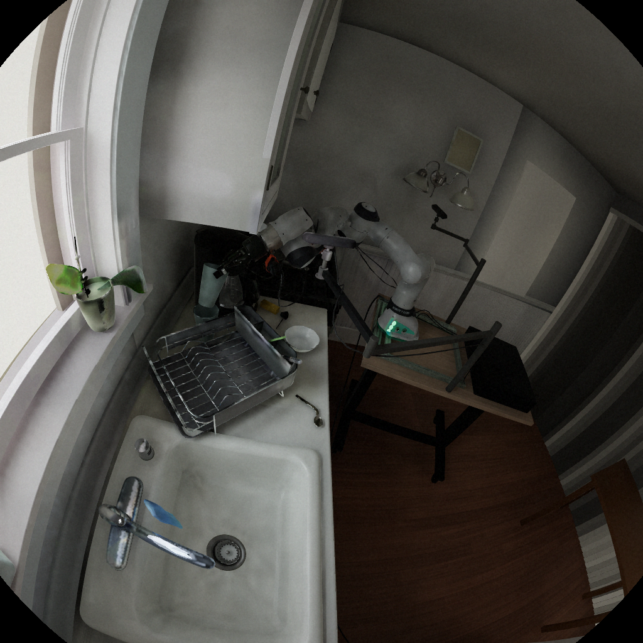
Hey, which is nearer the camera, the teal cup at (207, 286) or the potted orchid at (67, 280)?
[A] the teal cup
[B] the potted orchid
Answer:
B
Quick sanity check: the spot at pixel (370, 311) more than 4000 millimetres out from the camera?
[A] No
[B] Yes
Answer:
A
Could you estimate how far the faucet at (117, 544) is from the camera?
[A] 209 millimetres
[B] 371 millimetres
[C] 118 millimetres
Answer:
B
